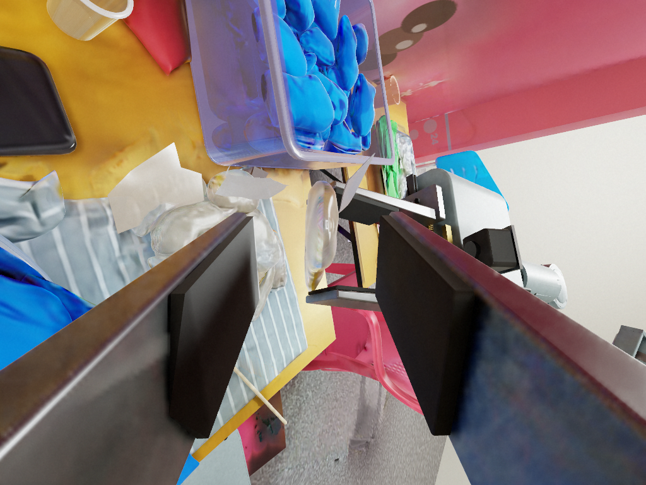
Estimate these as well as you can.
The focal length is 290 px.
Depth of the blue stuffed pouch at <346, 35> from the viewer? Roughly 41.8 cm from the viewpoint.
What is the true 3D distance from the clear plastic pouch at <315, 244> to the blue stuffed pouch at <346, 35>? Estimated: 43.7 cm.
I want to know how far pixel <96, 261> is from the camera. Close to 25.3 cm.
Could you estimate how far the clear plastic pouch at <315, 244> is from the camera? 9.9 cm.
